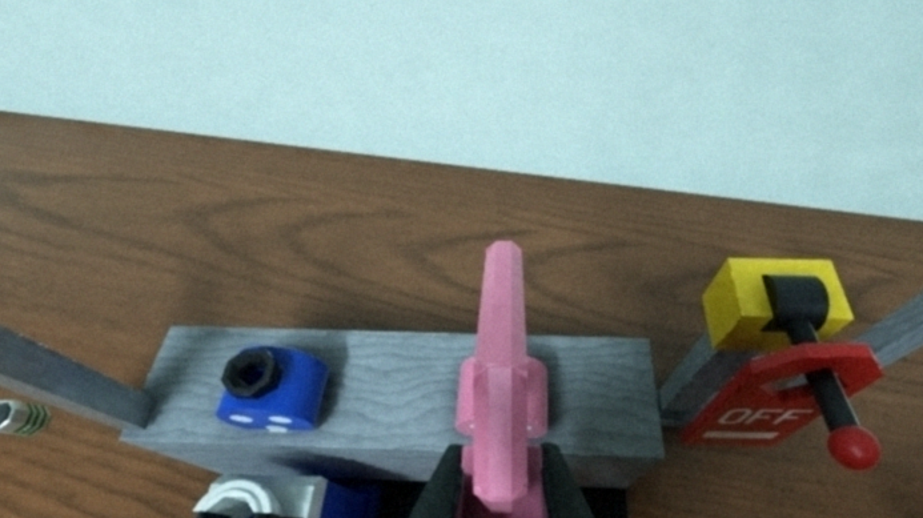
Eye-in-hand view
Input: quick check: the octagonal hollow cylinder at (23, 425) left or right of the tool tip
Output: Left
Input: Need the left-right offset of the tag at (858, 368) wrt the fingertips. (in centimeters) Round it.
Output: Right by 12 centimeters
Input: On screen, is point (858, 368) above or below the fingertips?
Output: Above
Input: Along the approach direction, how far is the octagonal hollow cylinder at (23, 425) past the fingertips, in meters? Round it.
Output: Around 0.10 meters
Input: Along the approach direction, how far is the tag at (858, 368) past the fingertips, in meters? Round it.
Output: Around 0.05 meters
